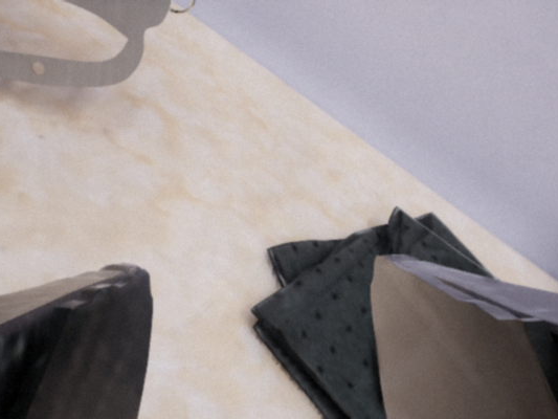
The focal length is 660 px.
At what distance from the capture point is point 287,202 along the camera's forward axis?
0.497 meters

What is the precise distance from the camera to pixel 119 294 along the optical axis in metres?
0.085

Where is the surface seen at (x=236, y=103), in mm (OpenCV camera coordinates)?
(-36, -88, 543)

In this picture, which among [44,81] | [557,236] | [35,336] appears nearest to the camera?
[35,336]

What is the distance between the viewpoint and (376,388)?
400 millimetres

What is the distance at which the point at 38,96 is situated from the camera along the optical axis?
42.0 cm

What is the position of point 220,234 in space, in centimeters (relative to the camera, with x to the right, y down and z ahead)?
(-3.9, 1.6, 43.5)

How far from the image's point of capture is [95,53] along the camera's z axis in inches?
18.94

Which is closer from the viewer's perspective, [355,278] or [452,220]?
[355,278]

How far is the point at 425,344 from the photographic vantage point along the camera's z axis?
8.0 cm

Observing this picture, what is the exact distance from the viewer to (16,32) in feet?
1.467

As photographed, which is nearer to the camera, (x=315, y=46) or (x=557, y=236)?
(x=315, y=46)

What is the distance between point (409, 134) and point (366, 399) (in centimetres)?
34.2

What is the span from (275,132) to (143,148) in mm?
138

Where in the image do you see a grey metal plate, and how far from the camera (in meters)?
(107, 74), 0.386 meters

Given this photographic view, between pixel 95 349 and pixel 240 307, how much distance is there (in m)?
0.332

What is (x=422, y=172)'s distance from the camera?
686mm

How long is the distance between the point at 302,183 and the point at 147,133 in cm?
13.3
